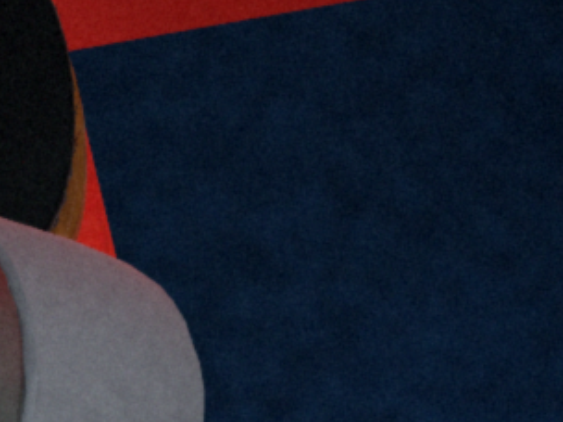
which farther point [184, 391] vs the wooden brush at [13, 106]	the wooden brush at [13, 106]
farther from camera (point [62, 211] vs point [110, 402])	point [62, 211]
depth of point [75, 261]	25.1 in
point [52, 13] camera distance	47.2 in
